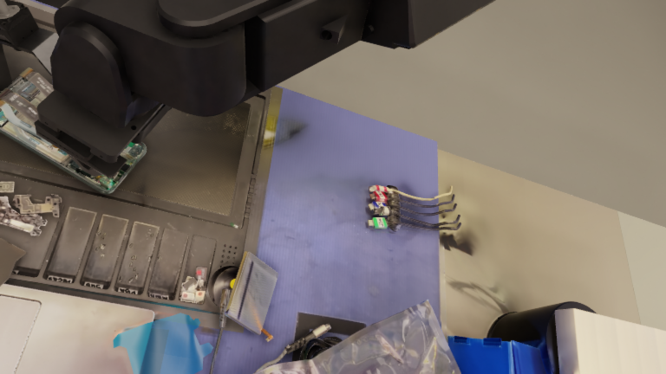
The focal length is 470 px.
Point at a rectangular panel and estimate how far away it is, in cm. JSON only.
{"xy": [247, 287], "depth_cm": 48.0}
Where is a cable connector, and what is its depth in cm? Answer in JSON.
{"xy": [387, 211], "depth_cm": 60.9}
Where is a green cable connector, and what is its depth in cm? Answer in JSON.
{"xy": [375, 222], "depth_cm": 60.3}
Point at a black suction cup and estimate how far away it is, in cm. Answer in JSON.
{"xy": [227, 279], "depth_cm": 48.0}
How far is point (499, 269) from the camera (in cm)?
69.7
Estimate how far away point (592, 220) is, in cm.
83.6
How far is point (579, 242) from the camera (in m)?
0.798
